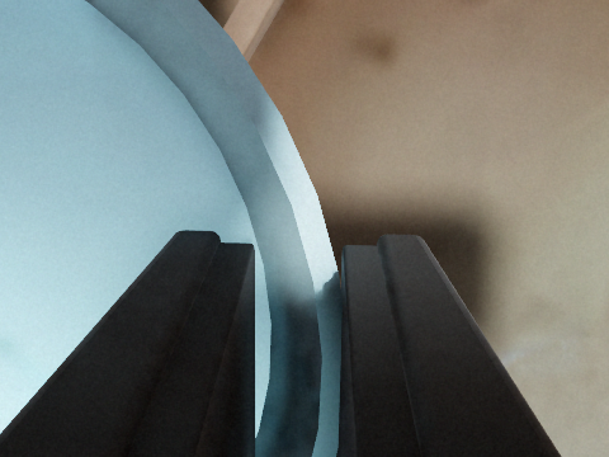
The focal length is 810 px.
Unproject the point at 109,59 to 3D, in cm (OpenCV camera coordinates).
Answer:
(-1.7, -1.5, 7.1)

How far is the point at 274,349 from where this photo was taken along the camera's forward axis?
0.245ft

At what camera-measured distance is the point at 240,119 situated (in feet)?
0.21

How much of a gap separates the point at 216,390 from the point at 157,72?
0.114 feet

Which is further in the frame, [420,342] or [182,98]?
[182,98]

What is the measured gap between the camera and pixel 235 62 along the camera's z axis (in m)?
0.06

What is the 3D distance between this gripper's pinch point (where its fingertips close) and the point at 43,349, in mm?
26

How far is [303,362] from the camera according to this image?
0.07m

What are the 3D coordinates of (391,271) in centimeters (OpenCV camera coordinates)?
(0.7, 0.3, 6.2)

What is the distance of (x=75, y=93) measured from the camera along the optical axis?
7.3cm

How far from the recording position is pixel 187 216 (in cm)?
7.4

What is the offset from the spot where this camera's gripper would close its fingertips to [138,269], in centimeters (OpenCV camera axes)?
(-1.5, -0.8, 0.2)

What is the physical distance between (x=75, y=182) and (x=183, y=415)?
3.9cm

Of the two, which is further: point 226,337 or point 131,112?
point 131,112

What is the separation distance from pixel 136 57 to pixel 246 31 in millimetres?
78

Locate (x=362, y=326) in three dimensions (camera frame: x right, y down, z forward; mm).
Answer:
(4, 6, 53)

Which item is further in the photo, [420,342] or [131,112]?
[131,112]

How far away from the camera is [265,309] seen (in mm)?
75

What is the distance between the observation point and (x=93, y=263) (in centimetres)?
7.7

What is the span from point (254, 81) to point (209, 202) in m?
0.01

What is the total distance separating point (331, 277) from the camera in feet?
0.22
